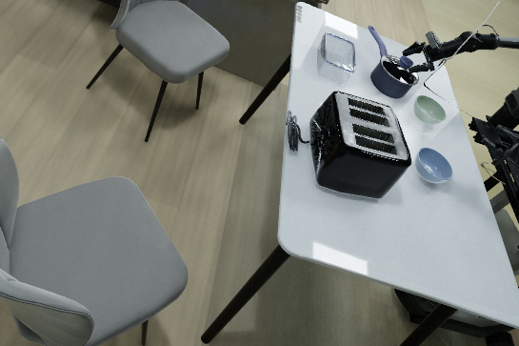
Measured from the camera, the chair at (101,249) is 1.3 m away.
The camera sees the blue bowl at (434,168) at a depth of 1.7 m.
